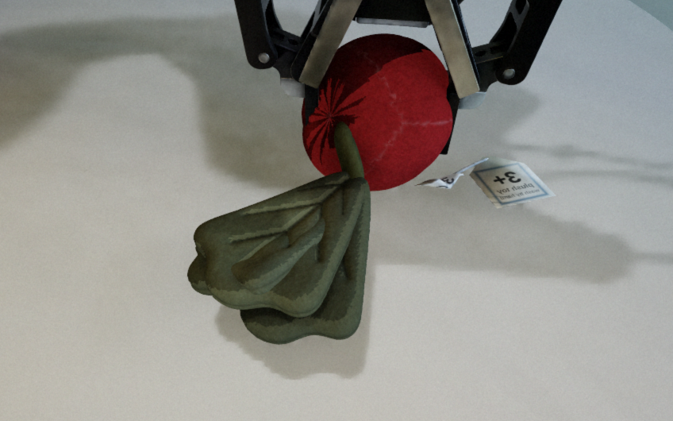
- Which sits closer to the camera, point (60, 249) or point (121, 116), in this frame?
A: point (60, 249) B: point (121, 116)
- A
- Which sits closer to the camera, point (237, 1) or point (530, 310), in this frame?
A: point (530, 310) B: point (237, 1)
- B
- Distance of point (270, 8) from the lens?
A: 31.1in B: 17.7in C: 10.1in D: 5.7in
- C
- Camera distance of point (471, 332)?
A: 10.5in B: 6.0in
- A
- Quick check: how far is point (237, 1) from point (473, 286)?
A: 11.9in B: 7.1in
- B
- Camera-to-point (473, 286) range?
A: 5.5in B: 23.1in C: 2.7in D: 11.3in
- D
